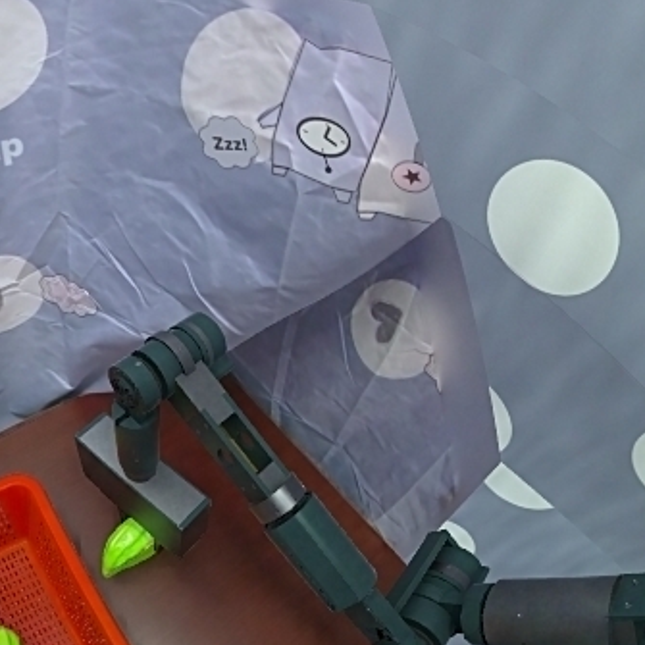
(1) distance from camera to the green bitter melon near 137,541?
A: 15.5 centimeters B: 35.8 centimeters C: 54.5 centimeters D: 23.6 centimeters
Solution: C
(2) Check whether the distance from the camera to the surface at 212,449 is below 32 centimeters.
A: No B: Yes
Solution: A
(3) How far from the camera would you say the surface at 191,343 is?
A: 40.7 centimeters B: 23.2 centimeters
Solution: A
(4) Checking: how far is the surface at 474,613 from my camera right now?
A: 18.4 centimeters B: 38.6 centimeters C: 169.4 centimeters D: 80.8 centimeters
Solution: B
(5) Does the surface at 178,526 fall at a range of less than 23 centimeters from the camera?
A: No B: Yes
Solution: A
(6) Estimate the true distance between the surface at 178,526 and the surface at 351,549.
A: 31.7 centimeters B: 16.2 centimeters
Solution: B
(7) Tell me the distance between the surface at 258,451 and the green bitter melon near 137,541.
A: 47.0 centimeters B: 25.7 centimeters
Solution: B
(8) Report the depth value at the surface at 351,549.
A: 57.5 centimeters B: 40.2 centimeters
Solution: B
